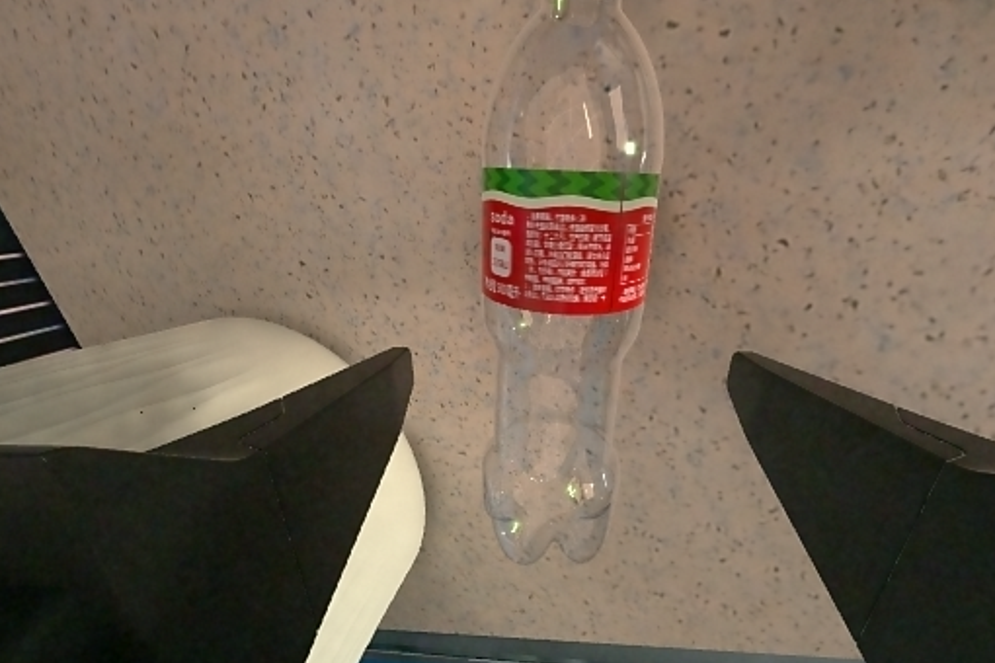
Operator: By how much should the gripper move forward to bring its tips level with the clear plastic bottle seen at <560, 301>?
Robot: 0.035 m
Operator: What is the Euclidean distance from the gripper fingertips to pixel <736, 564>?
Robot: 0.186 m
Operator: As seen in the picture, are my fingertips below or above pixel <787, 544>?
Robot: above
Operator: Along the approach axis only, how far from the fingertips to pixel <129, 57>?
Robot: 0.172 m
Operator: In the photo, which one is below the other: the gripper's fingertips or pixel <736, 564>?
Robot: pixel <736, 564>
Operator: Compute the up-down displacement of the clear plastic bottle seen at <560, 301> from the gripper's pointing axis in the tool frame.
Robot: 0.005 m up
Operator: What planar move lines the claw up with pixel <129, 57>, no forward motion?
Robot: 0.228 m left; 0.092 m up
